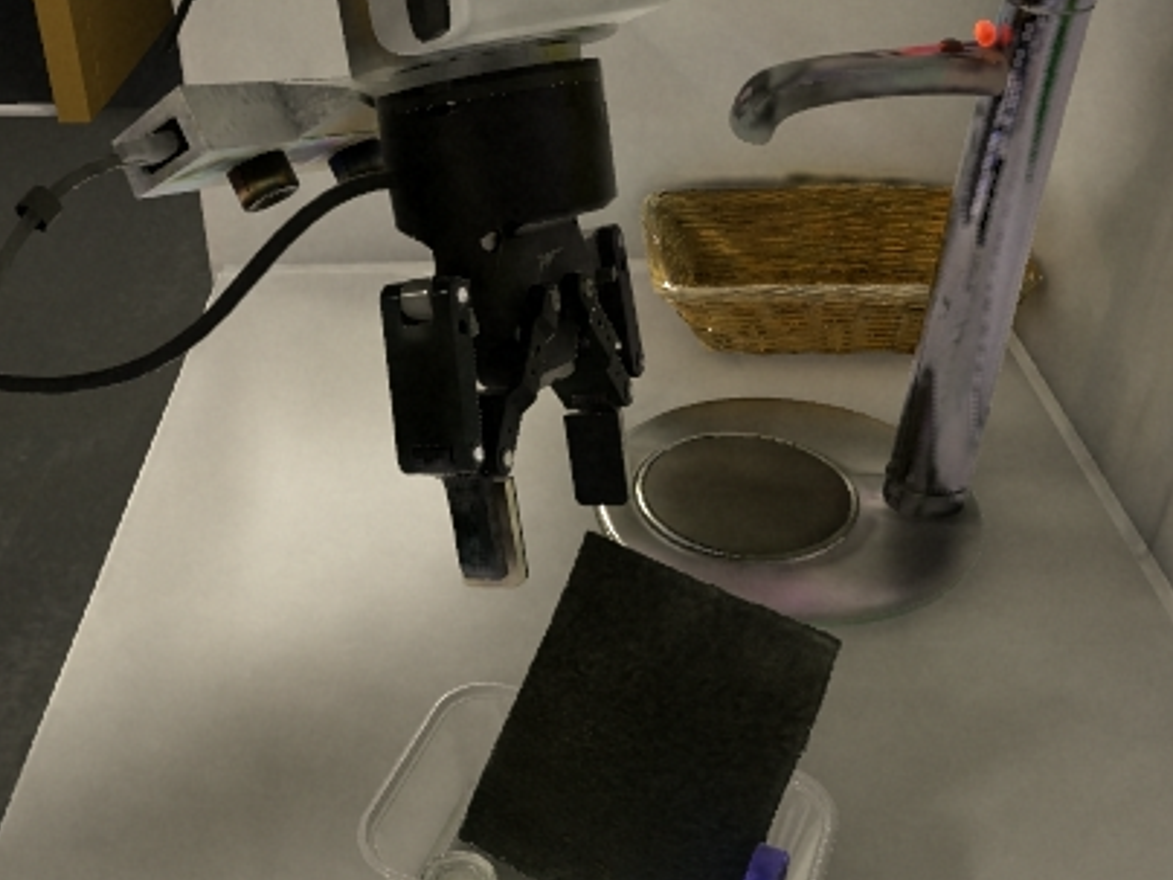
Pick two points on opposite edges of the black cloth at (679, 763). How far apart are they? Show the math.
Physical span ~ 11.6 cm
Edge pixels: (517, 694), (777, 806)
Span in pixels = sqrt((777 - 517)**2 + (806 - 694)**2) = 283 px
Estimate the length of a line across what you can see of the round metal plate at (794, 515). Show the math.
Physical span ~ 11.6 cm
Edge pixels: (645, 495), (849, 495)
Span in pixels = 849 - 645 = 204 px
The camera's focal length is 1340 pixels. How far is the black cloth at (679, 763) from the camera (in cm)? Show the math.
Depth = focal length * physical span / span in pixels = 1340 * 11.6 / 283 = 54.9 cm
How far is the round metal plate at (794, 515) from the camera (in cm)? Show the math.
Depth = focal length * physical span / span in pixels = 1340 * 11.6 / 204 = 76.2 cm
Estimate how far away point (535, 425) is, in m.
0.861
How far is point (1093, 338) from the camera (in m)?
0.794
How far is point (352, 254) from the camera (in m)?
1.049
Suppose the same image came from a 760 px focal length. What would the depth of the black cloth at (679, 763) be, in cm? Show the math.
Depth = focal length * physical span / span in pixels = 760 * 11.6 / 283 = 31.2 cm
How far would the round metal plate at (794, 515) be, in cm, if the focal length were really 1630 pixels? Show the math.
Depth = focal length * physical span / span in pixels = 1630 * 11.6 / 204 = 92.7 cm
